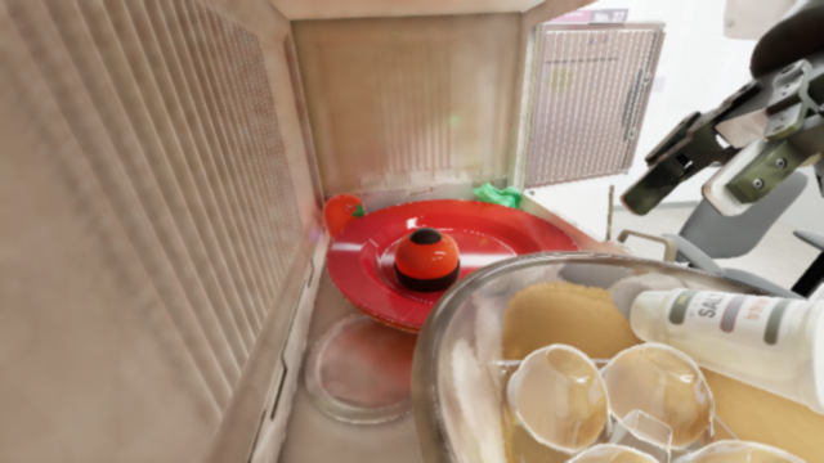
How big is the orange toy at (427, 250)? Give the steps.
Actual span ≈ 6.0 cm
Edges: (427, 227), (427, 292)
Span in pixels = 292 - 227 = 65 px
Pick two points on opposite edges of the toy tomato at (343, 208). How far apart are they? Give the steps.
Actual span ≈ 5.4 cm
Edges: (325, 223), (358, 198)
Span in pixels = sqrt((358 - 325)^2 + (223 - 198)^2) = 41 px
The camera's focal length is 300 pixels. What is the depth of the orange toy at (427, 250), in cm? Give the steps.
Distance = focal length * actual span / span in pixels = 300 * 6.0 / 65 = 27.7 cm
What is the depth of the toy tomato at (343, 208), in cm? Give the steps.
Distance = focal length * actual span / span in pixels = 300 * 5.4 / 41 = 39.5 cm
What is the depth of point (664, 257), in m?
1.298
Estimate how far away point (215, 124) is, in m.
0.156
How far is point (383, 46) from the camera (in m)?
0.361
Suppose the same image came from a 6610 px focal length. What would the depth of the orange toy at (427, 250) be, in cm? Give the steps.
Distance = focal length * actual span / span in pixels = 6610 * 6.0 / 65 = 610.2 cm
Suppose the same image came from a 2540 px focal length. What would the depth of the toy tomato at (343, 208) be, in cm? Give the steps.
Distance = focal length * actual span / span in pixels = 2540 * 5.4 / 41 = 334.5 cm
